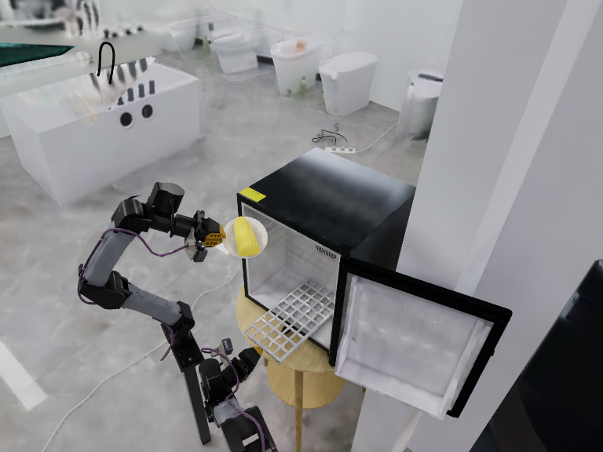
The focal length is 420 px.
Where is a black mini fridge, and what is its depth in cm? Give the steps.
Pixel: (410, 337)
Edges: (259, 180), (482, 372)
Span in the image = sqrt((482 - 259)^2 + (372 - 180)^2) = 294 px
Real span: about 82.0 cm
Distance = focal length * real span / span in the image = 420 * 82.0 / 294 = 117.1 cm
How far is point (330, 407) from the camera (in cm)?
200.1
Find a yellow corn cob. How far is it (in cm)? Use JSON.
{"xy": [241, 229], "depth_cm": 114.6}
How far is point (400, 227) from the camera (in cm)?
134.5
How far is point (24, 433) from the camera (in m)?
1.86
